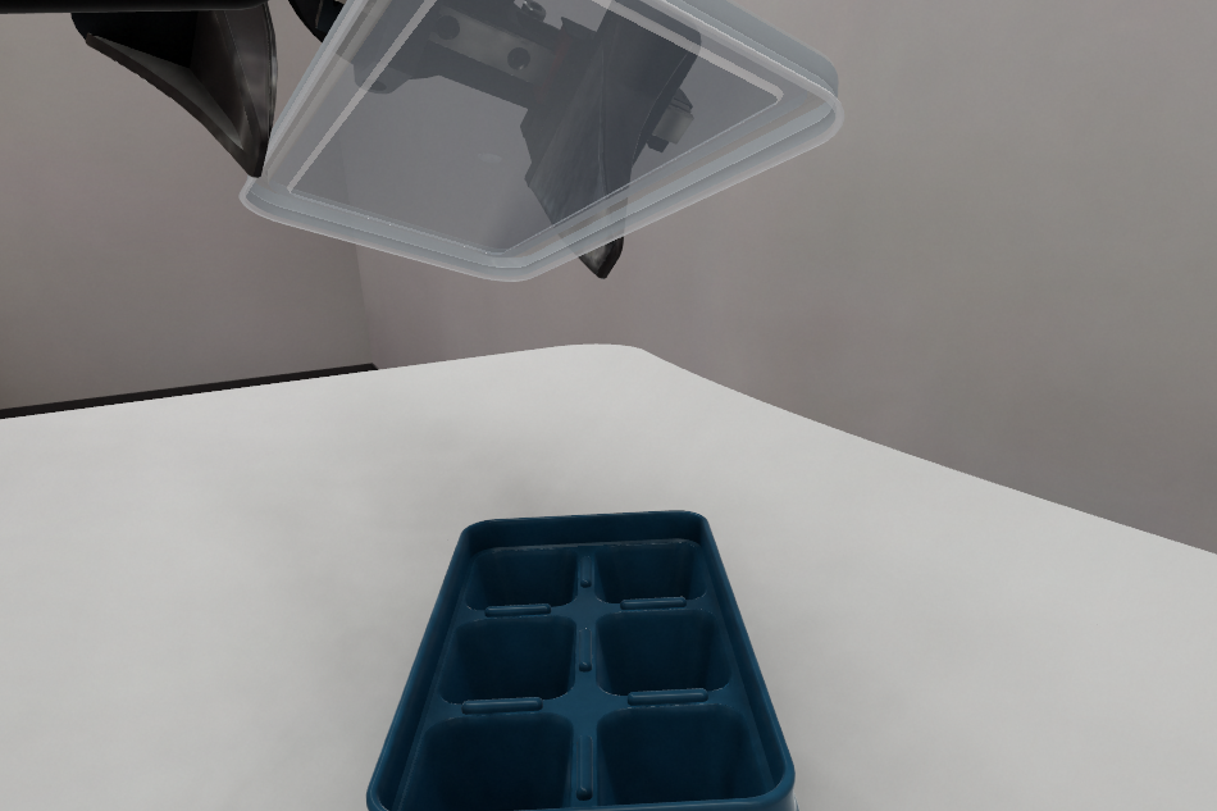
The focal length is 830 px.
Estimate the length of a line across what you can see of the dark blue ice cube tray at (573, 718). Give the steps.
Physical size ≈ 6.3 cm
Edges: (385, 739), (777, 716)
Apparent size = √((777 - 385)² + (739 - 716)²) = 393 px
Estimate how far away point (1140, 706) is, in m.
0.19
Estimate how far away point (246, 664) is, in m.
0.22
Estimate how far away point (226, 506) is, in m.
0.33
